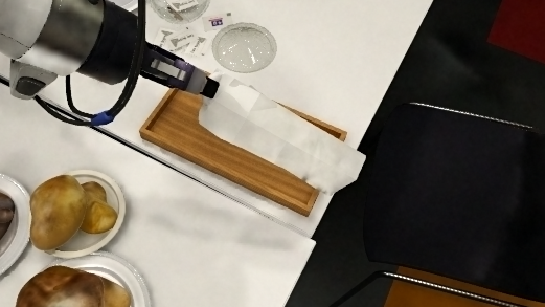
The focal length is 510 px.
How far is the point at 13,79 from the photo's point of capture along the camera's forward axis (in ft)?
1.509

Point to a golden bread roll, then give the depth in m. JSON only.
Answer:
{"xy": [67, 201], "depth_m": 0.717}

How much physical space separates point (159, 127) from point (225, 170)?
5.78 inches

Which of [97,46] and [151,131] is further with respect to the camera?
[151,131]

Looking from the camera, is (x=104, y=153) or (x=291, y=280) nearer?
(x=291, y=280)

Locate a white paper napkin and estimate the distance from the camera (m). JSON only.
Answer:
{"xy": [309, 148], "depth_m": 0.638}

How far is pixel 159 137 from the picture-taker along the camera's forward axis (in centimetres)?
82.5

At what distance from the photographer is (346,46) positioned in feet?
3.205

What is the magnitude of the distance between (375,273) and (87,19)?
85.1cm

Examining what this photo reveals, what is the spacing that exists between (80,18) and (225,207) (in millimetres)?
441

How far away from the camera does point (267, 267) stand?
0.758m

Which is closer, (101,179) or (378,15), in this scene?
(101,179)

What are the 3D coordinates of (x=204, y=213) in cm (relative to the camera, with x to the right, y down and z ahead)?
(-10.7, 9.3, 79.3)

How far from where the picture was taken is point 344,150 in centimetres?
66.2

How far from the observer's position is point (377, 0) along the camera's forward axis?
41.04 inches

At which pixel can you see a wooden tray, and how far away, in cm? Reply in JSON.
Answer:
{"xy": [272, 195], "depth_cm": 79.4}

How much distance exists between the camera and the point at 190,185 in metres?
0.814

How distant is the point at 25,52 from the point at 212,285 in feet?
1.463

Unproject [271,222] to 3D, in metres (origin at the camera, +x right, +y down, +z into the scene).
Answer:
(-0.002, 0.107, 0.793)

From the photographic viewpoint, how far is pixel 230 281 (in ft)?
2.444
